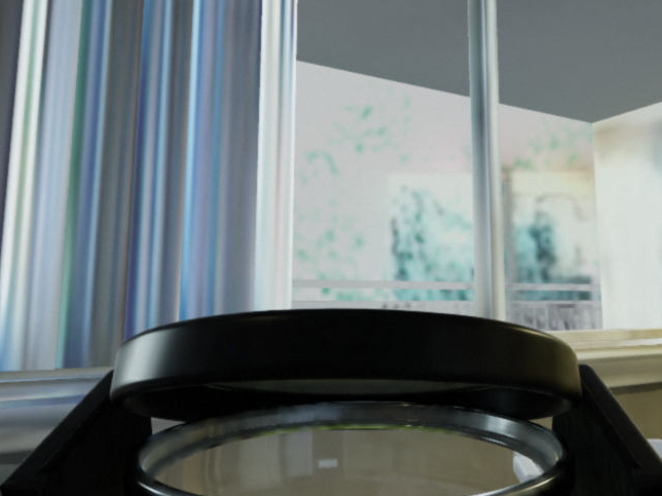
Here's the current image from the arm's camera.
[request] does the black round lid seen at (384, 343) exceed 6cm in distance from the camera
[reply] Yes.
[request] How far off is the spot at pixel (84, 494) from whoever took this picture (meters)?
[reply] Around 0.098m.
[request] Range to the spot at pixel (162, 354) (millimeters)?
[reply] Around 86mm.
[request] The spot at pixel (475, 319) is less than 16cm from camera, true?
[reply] Yes.
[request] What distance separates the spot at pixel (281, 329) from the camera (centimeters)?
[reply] Around 7.8cm.
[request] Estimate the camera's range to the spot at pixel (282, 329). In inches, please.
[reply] Around 3.1in.
